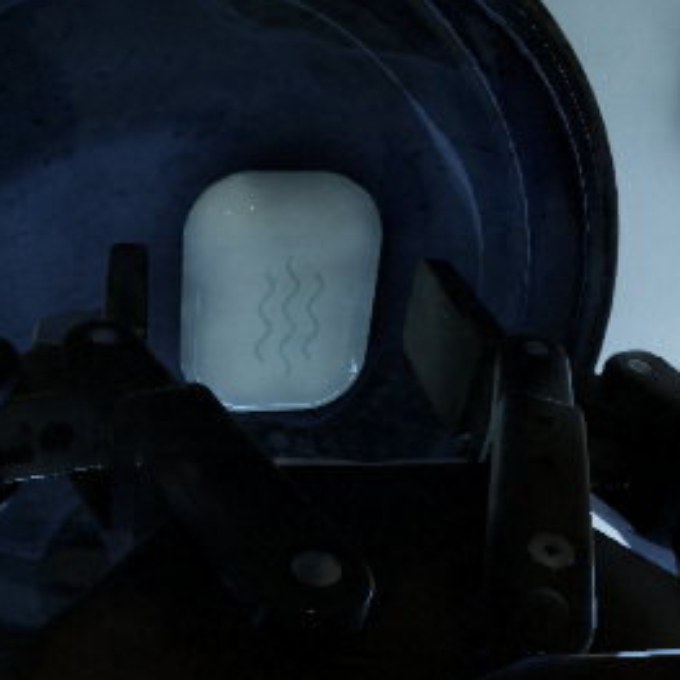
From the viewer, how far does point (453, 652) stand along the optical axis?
78mm

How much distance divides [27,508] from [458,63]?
0.475ft

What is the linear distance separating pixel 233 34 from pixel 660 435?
0.375ft

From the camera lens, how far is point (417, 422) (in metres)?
0.21

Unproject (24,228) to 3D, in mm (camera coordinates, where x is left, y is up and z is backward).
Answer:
(68, 24, -165)

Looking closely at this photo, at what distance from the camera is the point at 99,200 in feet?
0.56

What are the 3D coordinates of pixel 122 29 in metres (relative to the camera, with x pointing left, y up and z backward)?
(0.042, 0.062, -0.149)

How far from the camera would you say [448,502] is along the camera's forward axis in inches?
3.92

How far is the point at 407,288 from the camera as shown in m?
0.21

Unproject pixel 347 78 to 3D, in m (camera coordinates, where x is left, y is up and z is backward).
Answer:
(-0.003, 0.057, -0.171)

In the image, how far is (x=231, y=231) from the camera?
16.8 cm

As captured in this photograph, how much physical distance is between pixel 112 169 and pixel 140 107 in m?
0.01

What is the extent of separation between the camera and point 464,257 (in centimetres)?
19.7

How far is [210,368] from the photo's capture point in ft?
0.60

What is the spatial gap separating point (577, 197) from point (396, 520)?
0.10 meters

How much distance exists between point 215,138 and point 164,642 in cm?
12.5

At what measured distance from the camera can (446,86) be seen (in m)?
0.17
